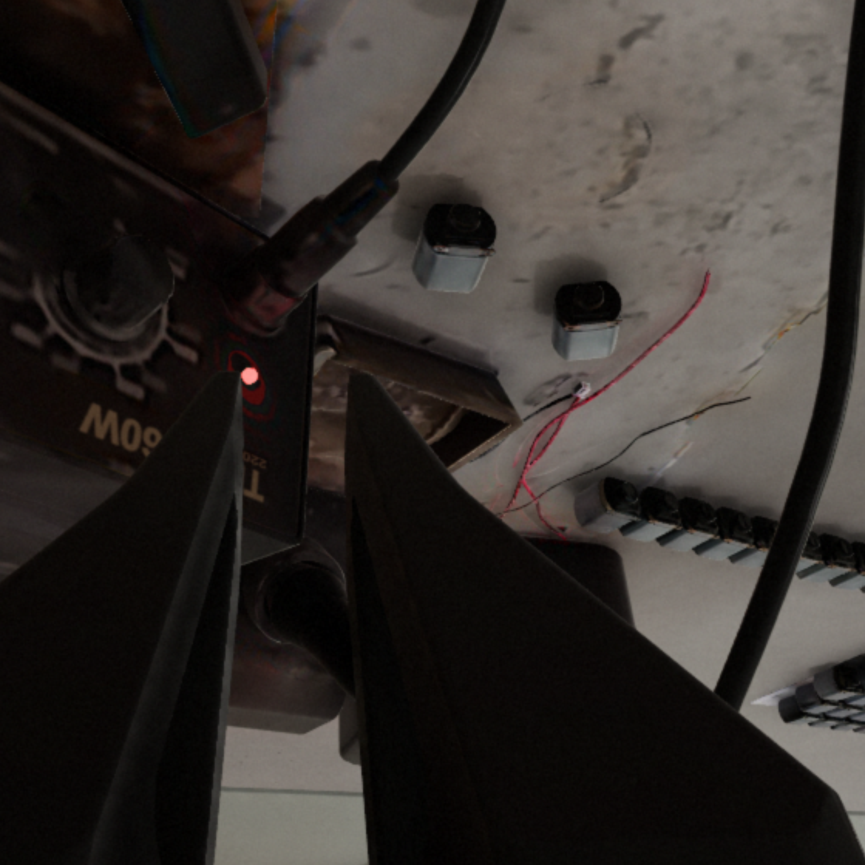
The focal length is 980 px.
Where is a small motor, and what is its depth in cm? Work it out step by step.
Position in the image: (581, 322)
Edges: (551, 321), (622, 321)
Apparent size = 622 - 551 = 71 px
Physical size ~ 2.0 cm
Depth = focal length * physical size / apparent size = 980 * 2.0 / 71 = 27.6 cm
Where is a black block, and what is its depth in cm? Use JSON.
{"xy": [196, 39], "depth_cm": 19.5}
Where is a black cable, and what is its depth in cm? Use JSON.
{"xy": [844, 263], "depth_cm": 17.3}
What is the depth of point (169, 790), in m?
0.096
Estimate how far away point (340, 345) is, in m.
0.285
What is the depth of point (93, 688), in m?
0.057
